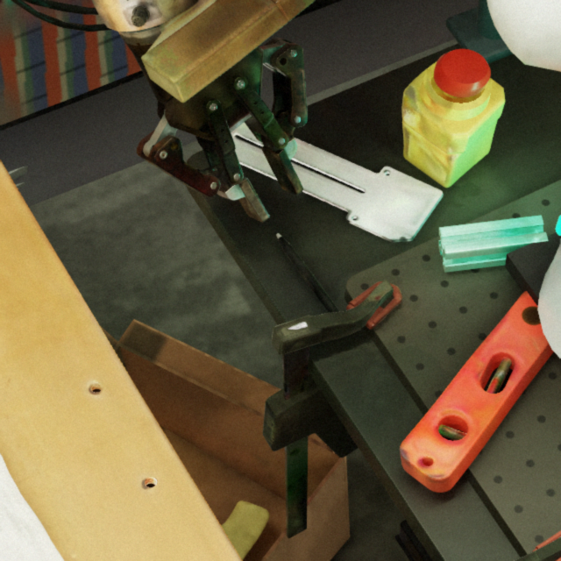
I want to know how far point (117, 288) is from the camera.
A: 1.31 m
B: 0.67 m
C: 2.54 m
C
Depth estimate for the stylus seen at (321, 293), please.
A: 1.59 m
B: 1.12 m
A
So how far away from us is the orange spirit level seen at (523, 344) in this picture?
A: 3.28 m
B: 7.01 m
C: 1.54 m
C
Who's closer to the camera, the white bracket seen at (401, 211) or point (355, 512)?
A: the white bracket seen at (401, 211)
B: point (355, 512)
A
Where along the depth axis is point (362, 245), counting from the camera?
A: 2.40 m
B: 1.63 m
B
